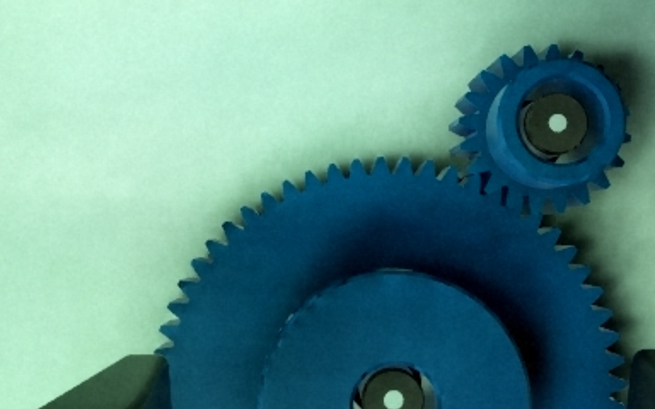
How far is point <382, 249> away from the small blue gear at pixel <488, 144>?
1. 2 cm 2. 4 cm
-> 1
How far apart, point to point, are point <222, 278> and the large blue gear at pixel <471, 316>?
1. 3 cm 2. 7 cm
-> 1
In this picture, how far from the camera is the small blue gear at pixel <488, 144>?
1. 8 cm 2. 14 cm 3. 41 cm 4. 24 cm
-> 2
